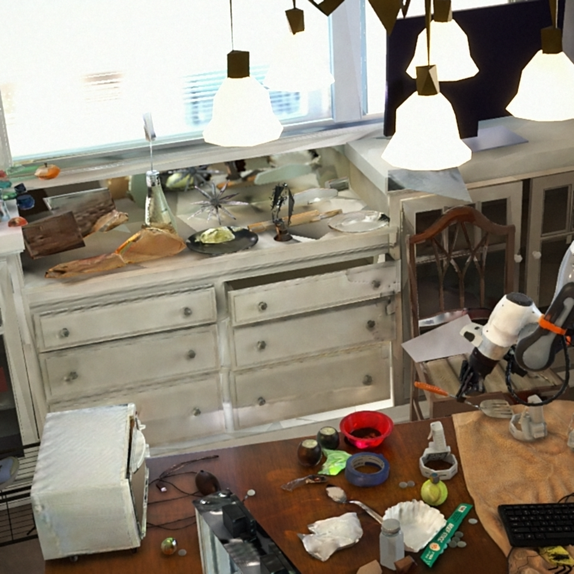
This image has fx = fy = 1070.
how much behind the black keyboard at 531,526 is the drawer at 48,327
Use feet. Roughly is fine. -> 4 feet
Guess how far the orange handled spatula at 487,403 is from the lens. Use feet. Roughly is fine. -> 10 feet
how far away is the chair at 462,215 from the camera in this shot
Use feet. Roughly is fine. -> 13 feet
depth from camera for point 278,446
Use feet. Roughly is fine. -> 9 feet
